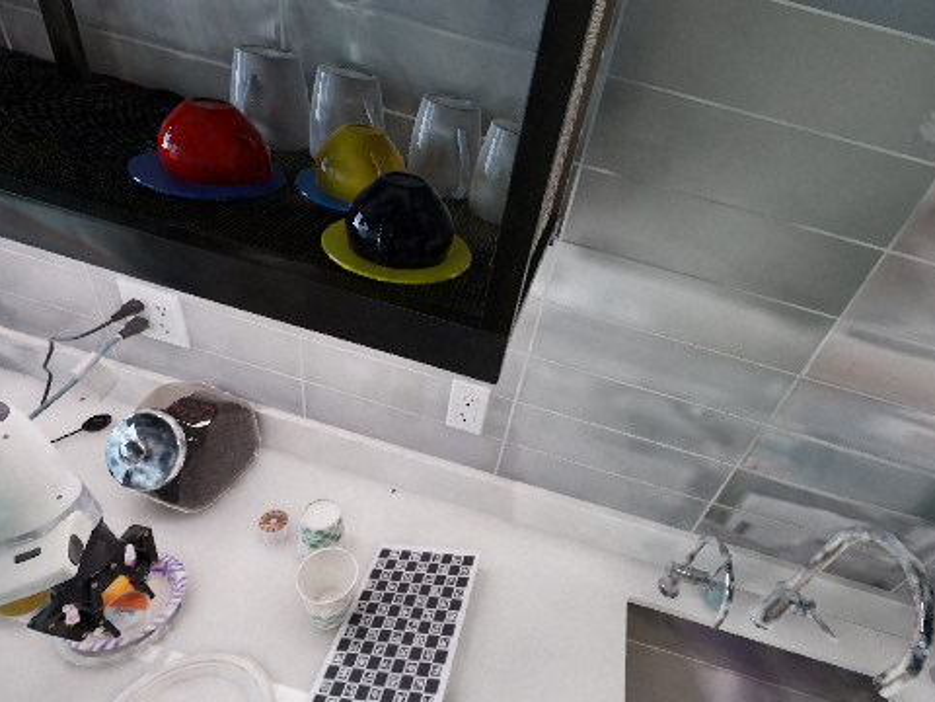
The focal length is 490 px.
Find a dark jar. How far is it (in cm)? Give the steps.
Position in the image: (223, 428)
Endpoints: (195, 380), (198, 510)
Size in pixels = √((198 − 195)² + (510 − 380)²) = 130 px
Physical size ≈ 23.4 cm
Depth = focal length × physical size / size in pixels = 490 × 23.4 / 130 = 88.2 cm
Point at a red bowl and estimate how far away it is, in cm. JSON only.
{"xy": [195, 135], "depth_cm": 44.5}
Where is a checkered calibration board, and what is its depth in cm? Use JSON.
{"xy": [410, 638], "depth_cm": 76.5}
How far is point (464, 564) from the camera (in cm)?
86.3
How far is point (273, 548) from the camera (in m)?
0.873
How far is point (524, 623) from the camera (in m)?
0.864
